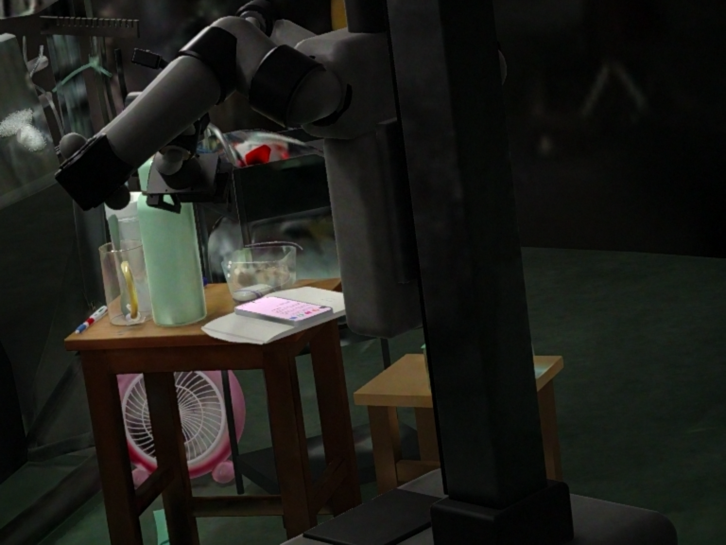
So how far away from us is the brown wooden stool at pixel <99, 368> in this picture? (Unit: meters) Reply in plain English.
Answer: The z-distance from the camera to the brown wooden stool at pixel <99, 368> is 3.65 meters.
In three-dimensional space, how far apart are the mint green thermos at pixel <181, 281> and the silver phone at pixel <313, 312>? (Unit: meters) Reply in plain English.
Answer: Straight-line distance, the mint green thermos at pixel <181, 281> to the silver phone at pixel <313, 312>: 0.22 meters.
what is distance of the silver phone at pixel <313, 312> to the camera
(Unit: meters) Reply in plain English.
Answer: Seen from the camera, the silver phone at pixel <313, 312> lies at a depth of 3.54 meters.
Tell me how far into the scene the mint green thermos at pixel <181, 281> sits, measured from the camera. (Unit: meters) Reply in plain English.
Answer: The camera sees the mint green thermos at pixel <181, 281> at a depth of 3.61 meters.
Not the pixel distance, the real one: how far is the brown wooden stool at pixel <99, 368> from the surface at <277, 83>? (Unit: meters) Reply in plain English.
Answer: The 3D distance between the brown wooden stool at pixel <99, 368> and the surface at <277, 83> comes to 0.73 meters.
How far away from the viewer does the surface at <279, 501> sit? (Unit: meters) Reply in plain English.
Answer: Relative to the camera, the surface at <279, 501> sits at a depth of 3.89 meters.
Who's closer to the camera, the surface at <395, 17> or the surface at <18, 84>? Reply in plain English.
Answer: Between the surface at <395, 17> and the surface at <18, 84>, the lens is nearest to the surface at <395, 17>.
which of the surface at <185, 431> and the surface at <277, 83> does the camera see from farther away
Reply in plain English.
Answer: Of the surface at <185, 431> and the surface at <277, 83>, the one farther from the camera is the surface at <185, 431>.
